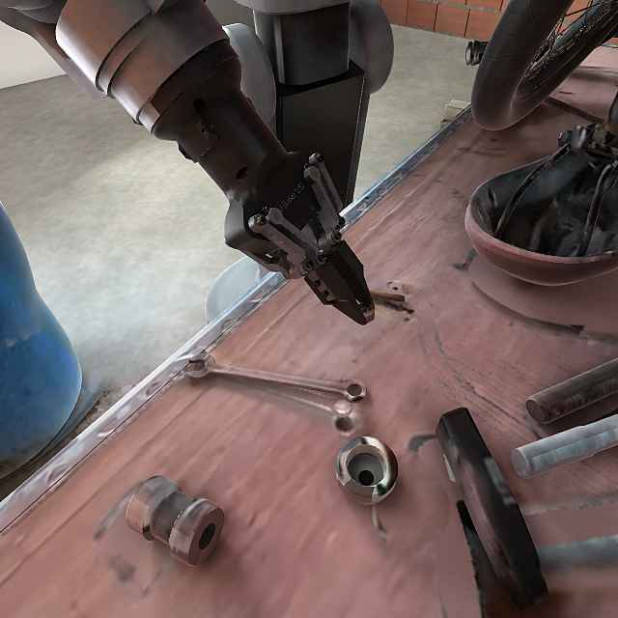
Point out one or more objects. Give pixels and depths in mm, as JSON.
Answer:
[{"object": "black tire", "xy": [513, 52], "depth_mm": 379}, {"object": "shiny metal cup", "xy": [343, 463], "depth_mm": 252}, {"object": "dark grey cylinder", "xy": [545, 408], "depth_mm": 273}]

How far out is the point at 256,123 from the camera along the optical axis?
245mm

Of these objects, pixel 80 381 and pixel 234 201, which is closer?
pixel 234 201

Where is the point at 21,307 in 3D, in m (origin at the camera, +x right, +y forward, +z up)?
(-0.686, 0.973, 0.003)

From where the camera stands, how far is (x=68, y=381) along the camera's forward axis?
47.32 inches

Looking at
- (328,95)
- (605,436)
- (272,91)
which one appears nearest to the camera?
(605,436)

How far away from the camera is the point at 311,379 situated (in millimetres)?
315

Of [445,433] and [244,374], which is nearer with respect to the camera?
[445,433]

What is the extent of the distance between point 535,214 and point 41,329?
1.175 m

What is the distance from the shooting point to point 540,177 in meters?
0.380

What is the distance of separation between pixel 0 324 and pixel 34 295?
171 mm

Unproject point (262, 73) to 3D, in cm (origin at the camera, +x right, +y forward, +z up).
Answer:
(-6.6, 57.6, 33.2)

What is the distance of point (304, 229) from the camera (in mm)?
305

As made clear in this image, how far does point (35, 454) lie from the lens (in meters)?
1.158

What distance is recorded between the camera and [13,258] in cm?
93.7

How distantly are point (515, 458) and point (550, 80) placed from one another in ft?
1.858

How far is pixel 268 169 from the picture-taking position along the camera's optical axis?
0.254 m

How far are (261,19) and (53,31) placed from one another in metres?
0.448
